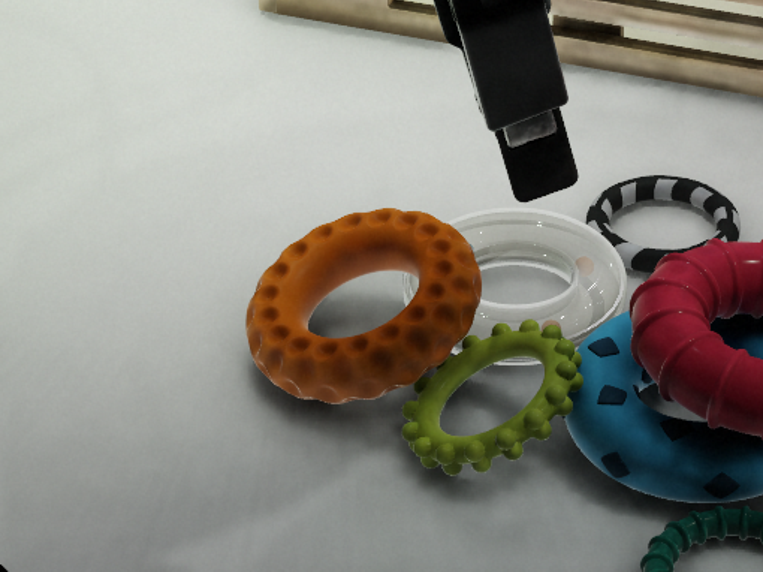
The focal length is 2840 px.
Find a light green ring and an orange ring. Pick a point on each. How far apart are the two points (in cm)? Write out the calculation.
Light green ring: pixel (528, 346), depth ≈ 100.0 cm
Orange ring: pixel (298, 294), depth ≈ 103.6 cm
Gap across the image ≈ 8.5 cm
Depth gap = 103.6 - 100.0 = 3.6 cm
Straight-line distance = √(gap across the image² + depth gap²) = √(8.5² + 3.6²) = 9.2 cm
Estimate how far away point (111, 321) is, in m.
1.062
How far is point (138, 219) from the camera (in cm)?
111.7
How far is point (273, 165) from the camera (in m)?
1.149
